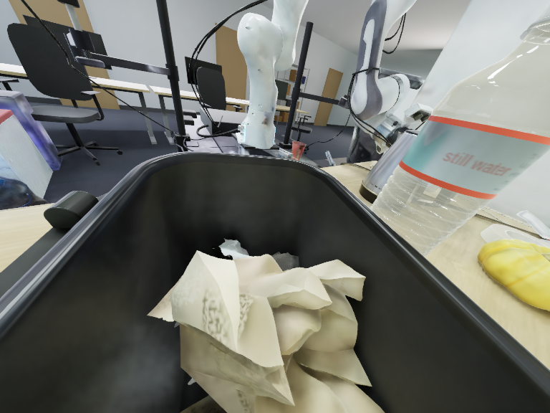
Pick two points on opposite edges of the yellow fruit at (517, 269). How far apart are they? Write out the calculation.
True span ≈ 9.3 cm
Edge pixels: (511, 291), (525, 241)
Span in pixels = √((525 - 511)² + (291 - 241)²) = 52 px
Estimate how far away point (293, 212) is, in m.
0.156
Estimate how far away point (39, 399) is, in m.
0.036
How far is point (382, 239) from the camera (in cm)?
7.9
